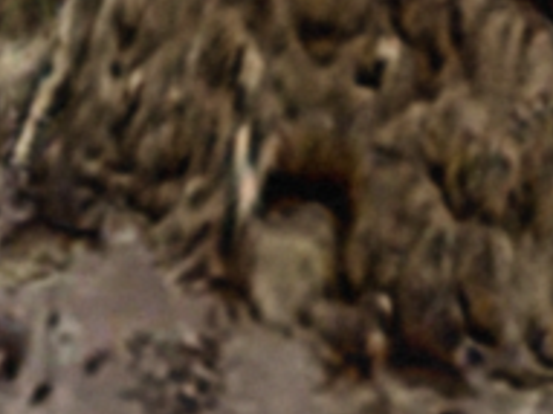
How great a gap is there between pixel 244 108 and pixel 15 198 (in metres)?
0.03

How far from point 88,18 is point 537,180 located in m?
0.06

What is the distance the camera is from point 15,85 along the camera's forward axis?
6.09 inches

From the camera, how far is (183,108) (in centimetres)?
14.6

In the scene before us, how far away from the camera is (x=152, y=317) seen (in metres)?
0.14

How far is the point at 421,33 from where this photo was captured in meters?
0.14

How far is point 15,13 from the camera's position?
15.6cm

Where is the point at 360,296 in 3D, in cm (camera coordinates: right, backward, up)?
(0.9, -14.1, -1.0)

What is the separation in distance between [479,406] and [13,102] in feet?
0.22

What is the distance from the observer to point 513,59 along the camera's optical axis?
14.0 cm

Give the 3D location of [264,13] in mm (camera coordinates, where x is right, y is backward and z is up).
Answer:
(-1, -143, 22)

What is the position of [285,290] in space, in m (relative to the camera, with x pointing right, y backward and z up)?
(0.001, -0.140, -0.009)

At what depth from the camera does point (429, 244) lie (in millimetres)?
141

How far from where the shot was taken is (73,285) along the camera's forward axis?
144 millimetres

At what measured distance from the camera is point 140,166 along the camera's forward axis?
0.15m
